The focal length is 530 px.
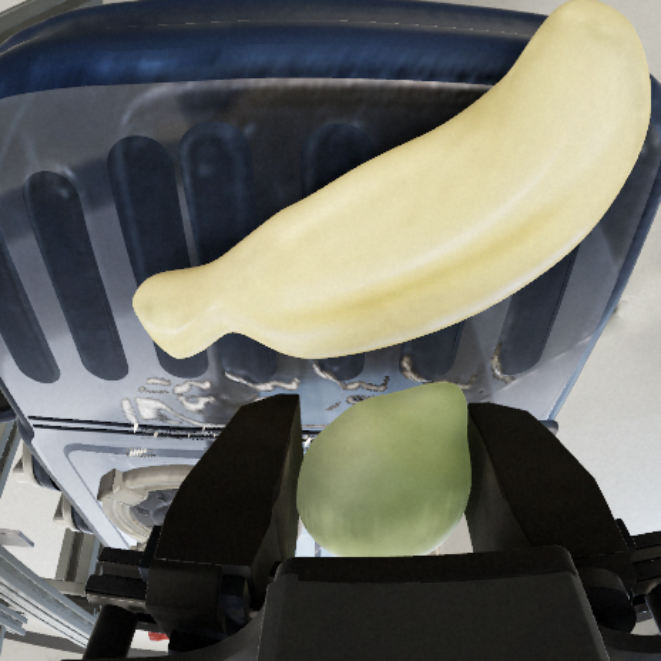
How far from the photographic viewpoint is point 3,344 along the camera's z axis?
13.2cm

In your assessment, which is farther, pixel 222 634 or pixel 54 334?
pixel 54 334

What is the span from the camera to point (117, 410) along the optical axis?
0.503 ft

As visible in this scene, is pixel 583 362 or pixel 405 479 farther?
pixel 583 362

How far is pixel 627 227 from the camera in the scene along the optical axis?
0.108 meters

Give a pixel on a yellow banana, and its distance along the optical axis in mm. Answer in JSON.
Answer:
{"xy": [365, 232], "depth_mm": 80}

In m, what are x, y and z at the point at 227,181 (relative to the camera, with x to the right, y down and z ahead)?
(-0.020, -0.029, 0.100)

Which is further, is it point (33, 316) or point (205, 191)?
point (33, 316)

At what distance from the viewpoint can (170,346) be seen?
0.313 ft

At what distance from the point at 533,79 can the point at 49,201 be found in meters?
0.097

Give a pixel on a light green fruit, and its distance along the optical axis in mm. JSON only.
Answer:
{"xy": [355, 479], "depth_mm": 92}

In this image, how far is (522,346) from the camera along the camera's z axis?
0.135 metres

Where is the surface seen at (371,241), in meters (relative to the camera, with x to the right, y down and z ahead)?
(0.006, -0.014, 0.080)

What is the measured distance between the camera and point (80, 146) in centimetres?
9.3

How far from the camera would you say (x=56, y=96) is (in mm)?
85

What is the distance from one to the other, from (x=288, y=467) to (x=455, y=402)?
0.033 m

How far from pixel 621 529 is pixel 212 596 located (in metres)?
0.065

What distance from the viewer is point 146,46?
0.272 feet

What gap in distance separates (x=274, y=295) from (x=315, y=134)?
1.26 inches
